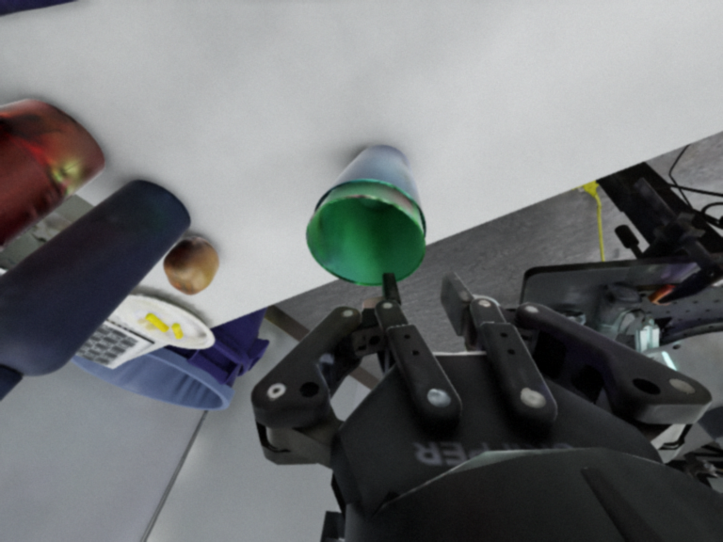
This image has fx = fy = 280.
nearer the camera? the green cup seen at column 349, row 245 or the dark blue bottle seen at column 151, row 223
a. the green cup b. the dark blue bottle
a. the green cup
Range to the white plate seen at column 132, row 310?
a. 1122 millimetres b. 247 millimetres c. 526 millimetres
c. 526 millimetres
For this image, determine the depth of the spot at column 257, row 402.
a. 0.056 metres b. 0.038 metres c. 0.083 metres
c. 0.083 metres
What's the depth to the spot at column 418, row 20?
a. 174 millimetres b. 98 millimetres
a. 174 millimetres
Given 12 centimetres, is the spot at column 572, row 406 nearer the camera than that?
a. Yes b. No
a. Yes
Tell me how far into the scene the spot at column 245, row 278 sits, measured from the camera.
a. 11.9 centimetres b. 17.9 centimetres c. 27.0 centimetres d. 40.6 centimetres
d. 40.6 centimetres
